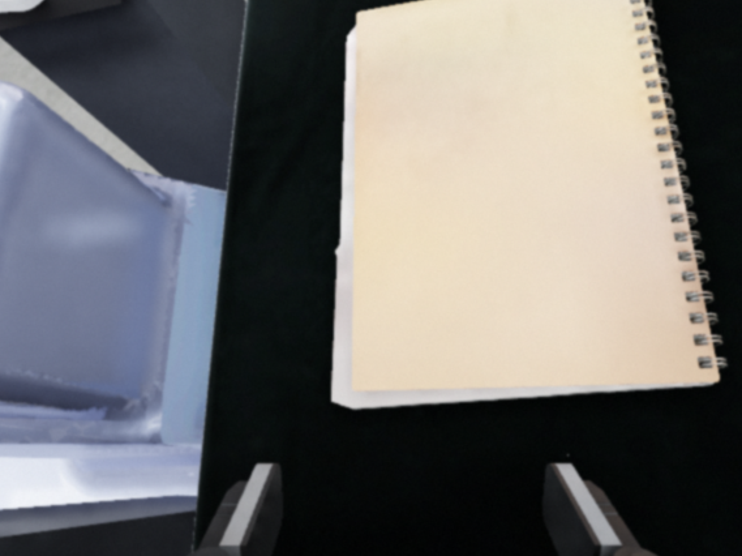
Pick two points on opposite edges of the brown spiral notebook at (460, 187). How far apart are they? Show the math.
Actual size: about 15.1 cm
Edge pixels: (341, 195), (680, 173)
Size in pixels = sqrt((680 - 341)^2 + (195 - 173)^2) = 340 px
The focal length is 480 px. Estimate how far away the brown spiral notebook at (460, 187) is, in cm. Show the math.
Distance = focal length * actual size / size in pixels = 480 * 15.1 / 340 = 21.3 cm
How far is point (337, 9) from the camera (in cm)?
29.1
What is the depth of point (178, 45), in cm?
39.6
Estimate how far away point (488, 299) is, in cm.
20.3
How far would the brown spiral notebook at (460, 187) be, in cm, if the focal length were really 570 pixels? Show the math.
Distance = focal length * actual size / size in pixels = 570 * 15.1 / 340 = 25.3 cm
